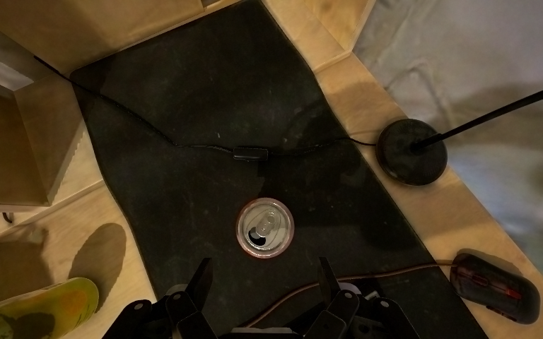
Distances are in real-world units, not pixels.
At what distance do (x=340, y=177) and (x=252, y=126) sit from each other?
0.585 feet

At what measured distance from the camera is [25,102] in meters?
0.347

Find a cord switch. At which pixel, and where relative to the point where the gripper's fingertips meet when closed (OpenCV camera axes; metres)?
[246, 152], offset (-0.037, -0.107, 0.148)

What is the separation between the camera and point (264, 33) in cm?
38.0

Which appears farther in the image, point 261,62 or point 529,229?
point 529,229

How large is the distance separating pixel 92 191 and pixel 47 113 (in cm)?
16.8

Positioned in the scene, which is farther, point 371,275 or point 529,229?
point 529,229

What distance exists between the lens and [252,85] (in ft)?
1.140

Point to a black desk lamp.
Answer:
(426, 158)

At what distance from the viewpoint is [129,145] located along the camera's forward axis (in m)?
0.320

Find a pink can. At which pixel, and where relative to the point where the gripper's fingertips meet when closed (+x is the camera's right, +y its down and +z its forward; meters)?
(261, 222), offset (-0.005, -0.024, 0.029)

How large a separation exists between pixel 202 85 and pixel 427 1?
2.114 feet

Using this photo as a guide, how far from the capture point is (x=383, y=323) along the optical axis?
9.8cm

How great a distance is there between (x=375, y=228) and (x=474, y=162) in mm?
587

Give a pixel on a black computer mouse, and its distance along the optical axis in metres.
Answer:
(497, 288), 0.268 metres

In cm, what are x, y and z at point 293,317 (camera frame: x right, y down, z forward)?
(3.3, 21.8, 28.2)

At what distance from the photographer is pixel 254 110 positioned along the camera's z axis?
1.115ft

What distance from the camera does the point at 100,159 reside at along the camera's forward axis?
31.4 cm

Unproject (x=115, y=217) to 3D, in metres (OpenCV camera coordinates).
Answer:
(-0.257, 0.079, 0.315)

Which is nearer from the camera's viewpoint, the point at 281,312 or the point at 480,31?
the point at 281,312

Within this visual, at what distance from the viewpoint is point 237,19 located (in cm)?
38.9
